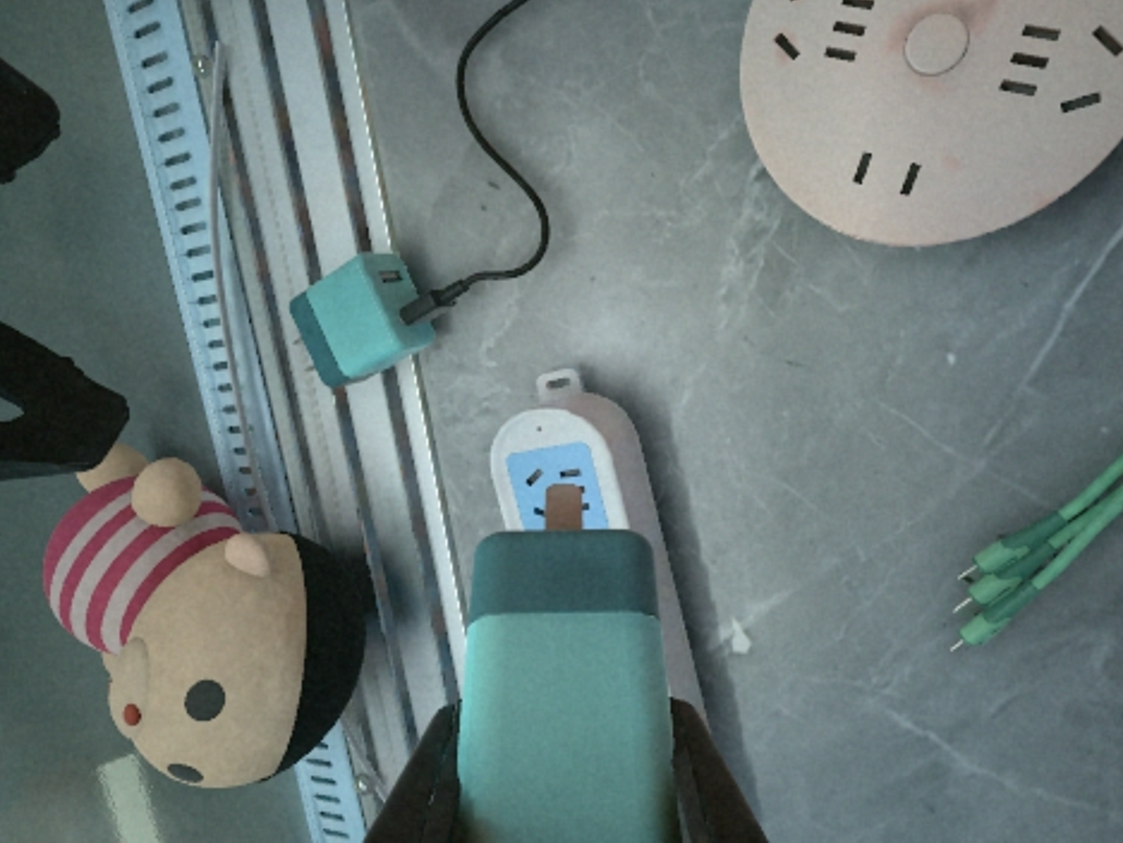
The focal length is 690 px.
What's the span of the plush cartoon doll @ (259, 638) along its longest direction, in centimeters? Best guess, 14.7 centimeters.
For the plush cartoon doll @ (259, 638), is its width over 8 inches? no
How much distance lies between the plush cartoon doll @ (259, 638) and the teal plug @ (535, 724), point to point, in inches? 8.9 inches or so.
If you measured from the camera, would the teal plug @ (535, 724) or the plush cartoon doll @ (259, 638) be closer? The teal plug is nearer the lens.
